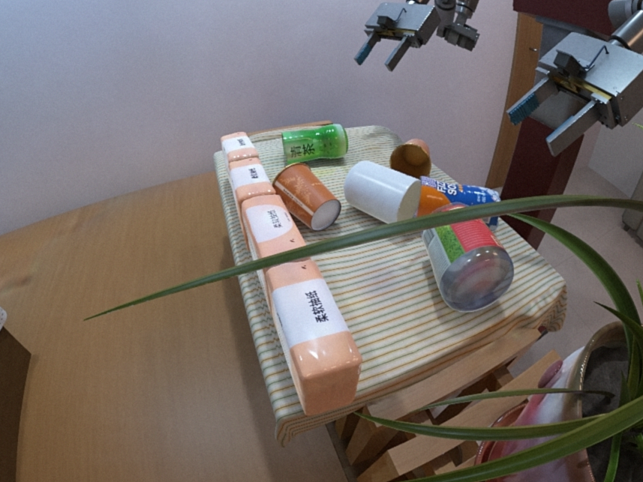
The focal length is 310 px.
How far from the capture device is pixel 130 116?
953 millimetres

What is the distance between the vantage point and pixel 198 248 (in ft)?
2.849

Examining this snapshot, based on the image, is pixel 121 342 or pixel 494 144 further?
pixel 494 144

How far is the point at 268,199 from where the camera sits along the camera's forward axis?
349mm

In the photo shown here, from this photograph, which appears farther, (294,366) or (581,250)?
(294,366)

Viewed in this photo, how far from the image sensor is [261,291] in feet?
1.179

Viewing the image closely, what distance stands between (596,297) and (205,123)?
2084 mm

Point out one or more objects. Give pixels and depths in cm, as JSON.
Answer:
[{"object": "small orange cup", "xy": [326, 208], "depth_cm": 42.2}, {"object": "clear bottle", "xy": [472, 250], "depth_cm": 28.7}, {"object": "green plastic bottle", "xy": [309, 142], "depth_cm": 56.6}, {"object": "potted plant", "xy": [604, 419], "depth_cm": 4.9}, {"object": "orange tissue pack", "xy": [307, 320], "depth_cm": 22.7}, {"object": "white cup", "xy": [373, 179], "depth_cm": 42.0}]

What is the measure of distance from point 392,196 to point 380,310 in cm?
15.2

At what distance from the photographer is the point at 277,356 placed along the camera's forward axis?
0.295 m

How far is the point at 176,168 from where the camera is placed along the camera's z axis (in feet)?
3.805

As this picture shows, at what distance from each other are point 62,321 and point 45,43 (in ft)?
3.155

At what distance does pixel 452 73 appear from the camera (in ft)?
4.347

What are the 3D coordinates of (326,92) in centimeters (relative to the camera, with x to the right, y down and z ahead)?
(2.9, -61.1, 119.5)

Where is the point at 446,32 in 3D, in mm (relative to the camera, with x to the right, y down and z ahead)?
(396, -636, 766)

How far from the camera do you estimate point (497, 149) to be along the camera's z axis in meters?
1.739

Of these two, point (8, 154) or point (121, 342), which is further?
point (8, 154)

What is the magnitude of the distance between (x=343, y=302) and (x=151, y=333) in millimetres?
535
